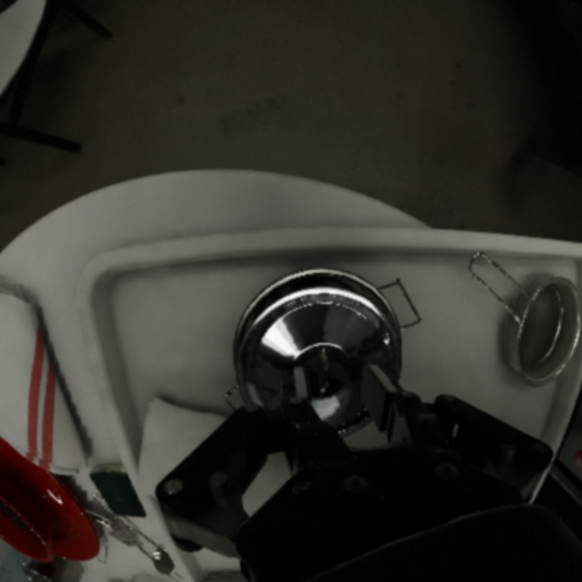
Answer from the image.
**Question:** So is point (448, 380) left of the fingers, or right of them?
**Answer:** right

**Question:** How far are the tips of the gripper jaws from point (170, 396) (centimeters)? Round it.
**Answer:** 13

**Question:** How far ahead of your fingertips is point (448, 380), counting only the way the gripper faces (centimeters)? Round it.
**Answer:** 5

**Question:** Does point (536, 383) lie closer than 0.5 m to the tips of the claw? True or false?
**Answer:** True

